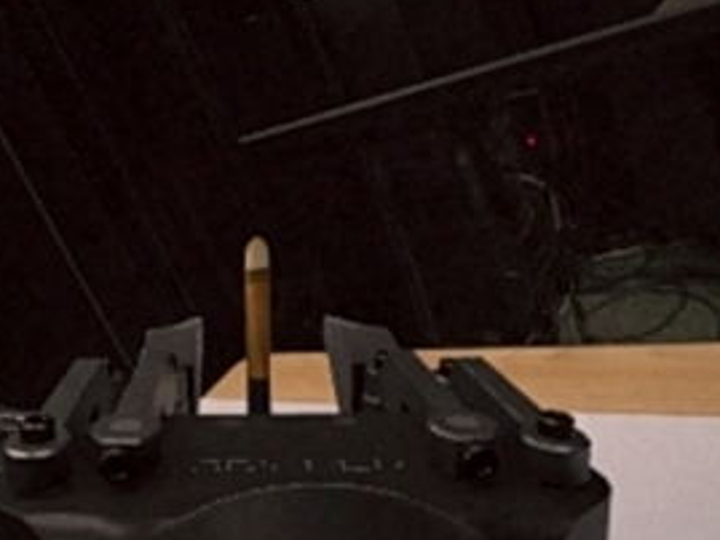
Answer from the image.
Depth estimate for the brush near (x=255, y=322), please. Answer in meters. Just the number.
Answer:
0.246
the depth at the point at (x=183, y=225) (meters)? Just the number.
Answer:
1.875
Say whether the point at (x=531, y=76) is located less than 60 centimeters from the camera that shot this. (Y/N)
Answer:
N
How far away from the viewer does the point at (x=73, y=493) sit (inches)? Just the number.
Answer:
4.4
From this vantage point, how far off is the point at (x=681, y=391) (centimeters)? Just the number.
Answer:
52.8
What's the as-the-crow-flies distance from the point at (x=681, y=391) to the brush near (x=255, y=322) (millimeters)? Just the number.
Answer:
365
